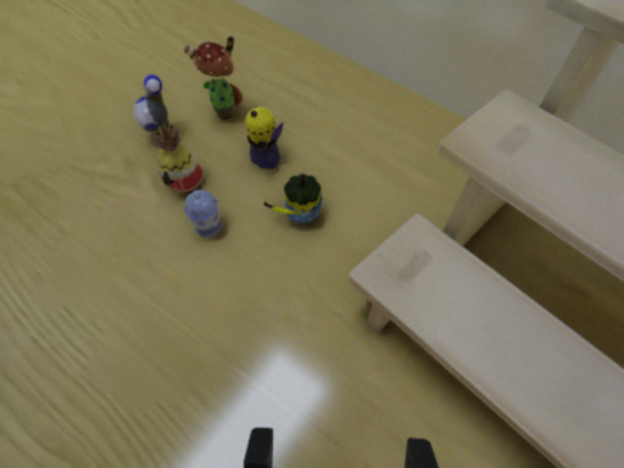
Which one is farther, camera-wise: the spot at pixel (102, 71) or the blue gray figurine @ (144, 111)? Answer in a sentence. The spot at pixel (102, 71) sits farther back.
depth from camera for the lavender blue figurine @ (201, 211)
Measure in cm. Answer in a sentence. That's 32.2 cm.
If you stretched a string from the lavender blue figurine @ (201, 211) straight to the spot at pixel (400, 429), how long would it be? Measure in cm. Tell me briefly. Straight line: 19.1 cm.
